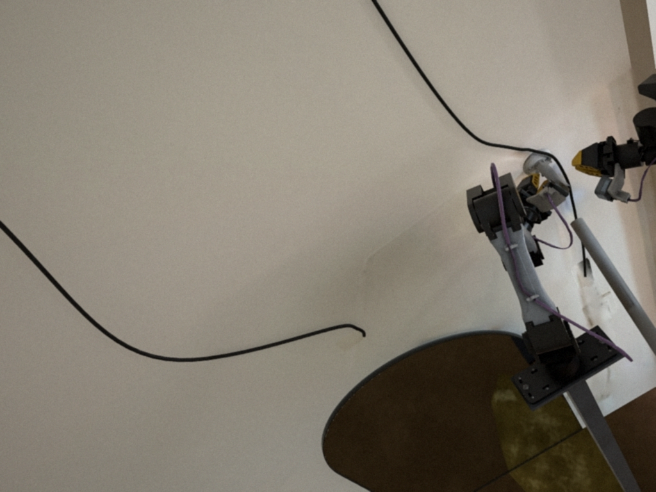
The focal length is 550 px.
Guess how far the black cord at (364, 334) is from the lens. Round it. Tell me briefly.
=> Roughly 155 cm.
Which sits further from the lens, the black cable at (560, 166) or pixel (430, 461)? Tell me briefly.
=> Pixel (430, 461), by depth.
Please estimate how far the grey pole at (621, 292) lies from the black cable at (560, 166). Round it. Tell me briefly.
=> That's roughly 33 cm.
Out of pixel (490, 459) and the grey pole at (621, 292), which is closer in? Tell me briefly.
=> That would be the grey pole at (621, 292).
